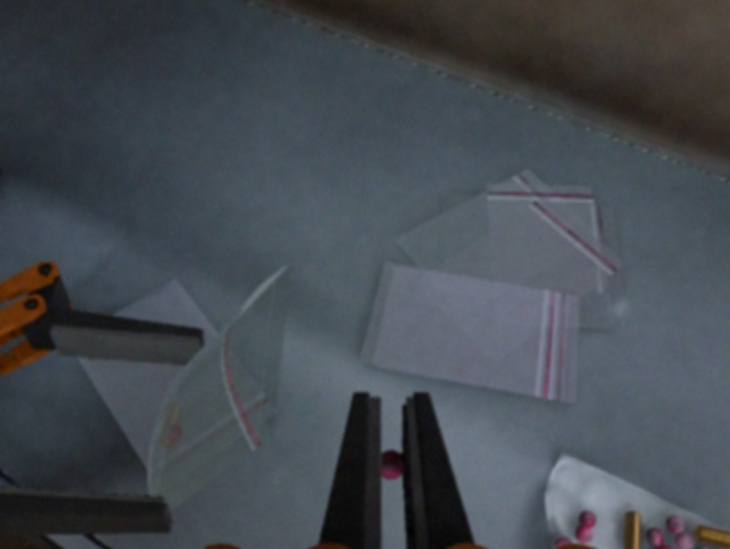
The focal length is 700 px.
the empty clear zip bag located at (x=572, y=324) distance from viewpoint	389 mm
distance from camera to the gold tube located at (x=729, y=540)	317 mm
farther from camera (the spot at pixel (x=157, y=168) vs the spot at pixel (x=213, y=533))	the spot at pixel (x=157, y=168)
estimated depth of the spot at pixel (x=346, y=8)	794 mm
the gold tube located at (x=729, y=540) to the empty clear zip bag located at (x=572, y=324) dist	128 mm
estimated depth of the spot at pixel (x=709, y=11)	584 mm
